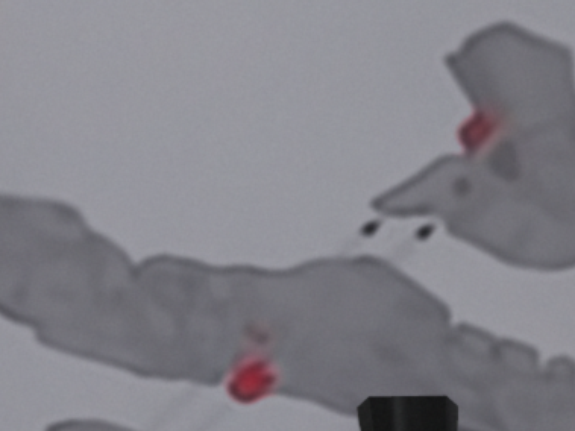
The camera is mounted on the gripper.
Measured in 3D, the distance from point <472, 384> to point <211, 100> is 1.7 inches.
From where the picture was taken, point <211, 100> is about 4.8 inches away.
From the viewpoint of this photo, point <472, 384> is 5.3 inches away.
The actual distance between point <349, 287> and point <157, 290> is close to 0.8 inches.
